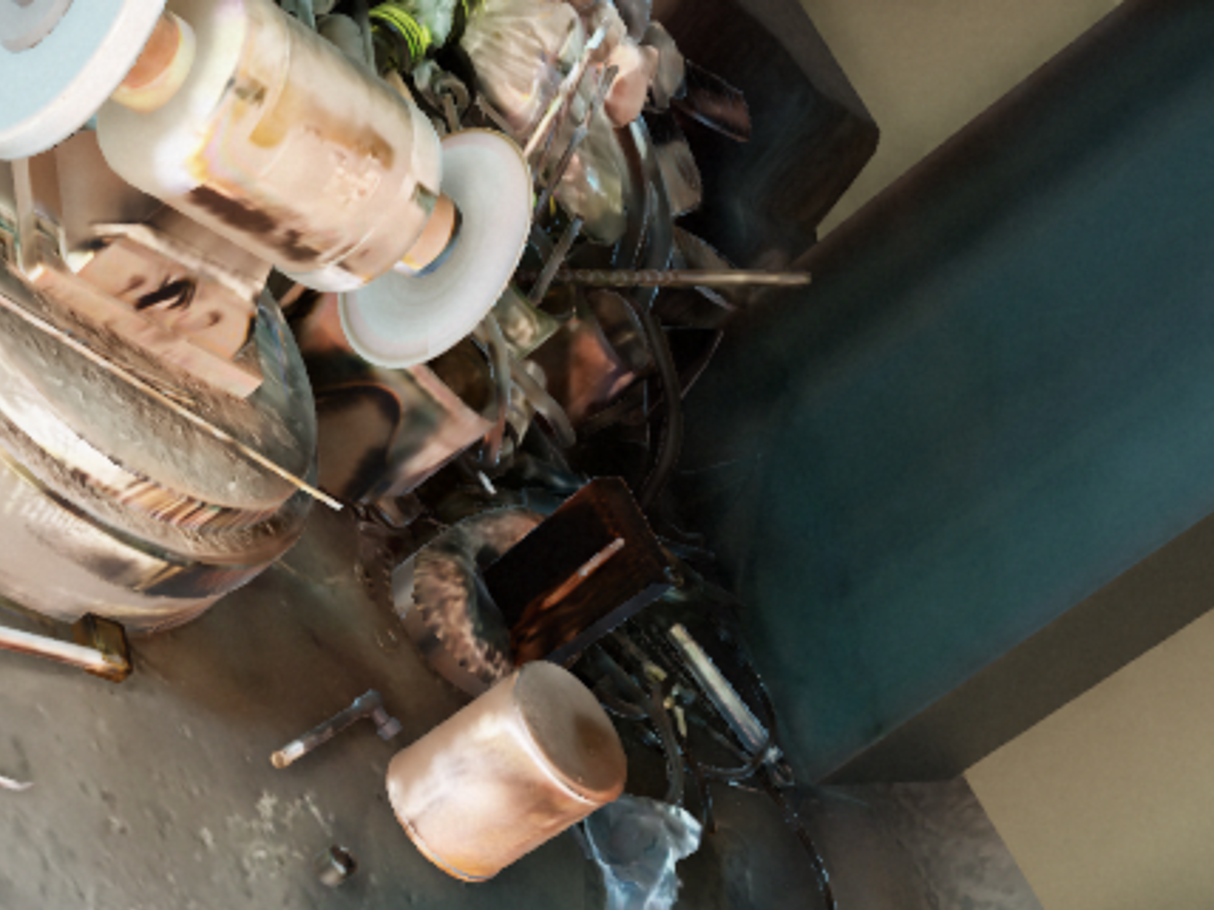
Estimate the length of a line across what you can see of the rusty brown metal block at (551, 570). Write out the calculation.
Real size ≈ 21.4 cm
Edges: (420, 651), (643, 515)
Size in the image = sqrt((643 - 420)^2 + (651 - 515)^2) = 261 px
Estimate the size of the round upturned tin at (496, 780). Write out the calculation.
Real size ≈ 17.6 cm
Edges: (411, 837), (603, 709)
Size in the image = sqrt((603 - 411)^2 + (837 - 709)^2) = 231 px
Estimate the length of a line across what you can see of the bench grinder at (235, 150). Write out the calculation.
Real size ≈ 24.5 cm
Edges: (129, 336), (306, 26)
Size in the image = sqrt((306 - 129)^2 + (336 - 26)^2) = 357 px
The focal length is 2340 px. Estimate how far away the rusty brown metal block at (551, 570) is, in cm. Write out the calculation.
Distance = focal length * real size / size in the image = 2340 * 21.4 / 261 = 191.9 cm
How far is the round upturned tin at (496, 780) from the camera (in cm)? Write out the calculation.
Distance = focal length * real size / size in the image = 2340 * 17.6 / 231 = 178.3 cm
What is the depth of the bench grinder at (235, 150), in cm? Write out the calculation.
Distance = focal length * real size / size in the image = 2340 * 24.5 / 357 = 160.6 cm
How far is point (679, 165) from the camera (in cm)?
249.0
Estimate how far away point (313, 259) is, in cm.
159.6
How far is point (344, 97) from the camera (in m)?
1.551
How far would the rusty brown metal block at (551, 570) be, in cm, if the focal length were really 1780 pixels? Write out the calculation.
Distance = focal length * real size / size in the image = 1780 * 21.4 / 261 = 145.9 cm
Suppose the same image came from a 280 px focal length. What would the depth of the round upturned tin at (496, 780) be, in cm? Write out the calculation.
Distance = focal length * real size / size in the image = 280 * 17.6 / 231 = 21.3 cm
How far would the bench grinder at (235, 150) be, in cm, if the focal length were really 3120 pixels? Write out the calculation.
Distance = focal length * real size / size in the image = 3120 * 24.5 / 357 = 214.1 cm
